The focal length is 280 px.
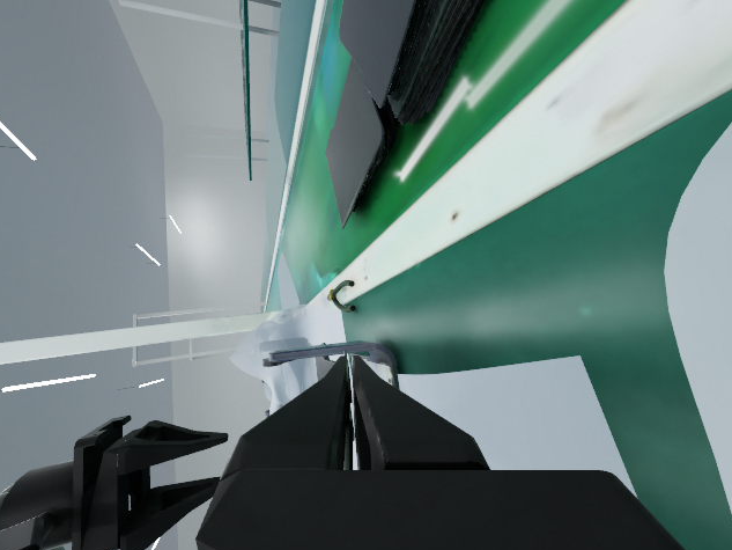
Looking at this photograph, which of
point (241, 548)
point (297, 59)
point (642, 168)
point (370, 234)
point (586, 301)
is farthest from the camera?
point (297, 59)

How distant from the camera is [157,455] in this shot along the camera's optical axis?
207 millimetres

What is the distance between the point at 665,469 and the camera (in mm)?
116

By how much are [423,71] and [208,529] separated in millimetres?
262

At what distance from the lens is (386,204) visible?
0.323 meters

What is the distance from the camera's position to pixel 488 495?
0.046 meters

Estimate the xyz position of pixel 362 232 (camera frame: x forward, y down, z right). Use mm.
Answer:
(394, -60, -11)

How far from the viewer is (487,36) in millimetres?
186

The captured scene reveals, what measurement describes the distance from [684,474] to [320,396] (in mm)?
140

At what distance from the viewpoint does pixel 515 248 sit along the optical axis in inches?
6.60

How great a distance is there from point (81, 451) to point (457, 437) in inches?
11.15

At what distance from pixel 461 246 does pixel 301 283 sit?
2.434 ft

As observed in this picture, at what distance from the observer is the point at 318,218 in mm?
616

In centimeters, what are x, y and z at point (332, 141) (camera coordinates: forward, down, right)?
(38.1, -18.3, -5.2)

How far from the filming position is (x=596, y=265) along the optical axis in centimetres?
13.2

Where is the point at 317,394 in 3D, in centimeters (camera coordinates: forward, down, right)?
(7.6, 3.4, -1.5)

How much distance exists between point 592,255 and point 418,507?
0.136 meters

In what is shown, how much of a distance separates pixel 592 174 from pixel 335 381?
14.0 centimetres

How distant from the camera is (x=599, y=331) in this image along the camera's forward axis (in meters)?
0.133

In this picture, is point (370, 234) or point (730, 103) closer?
point (730, 103)

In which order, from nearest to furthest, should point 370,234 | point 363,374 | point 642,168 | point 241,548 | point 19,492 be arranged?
point 241,548
point 363,374
point 642,168
point 19,492
point 370,234

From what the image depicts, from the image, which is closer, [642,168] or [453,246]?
[642,168]

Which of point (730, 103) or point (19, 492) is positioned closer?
point (730, 103)
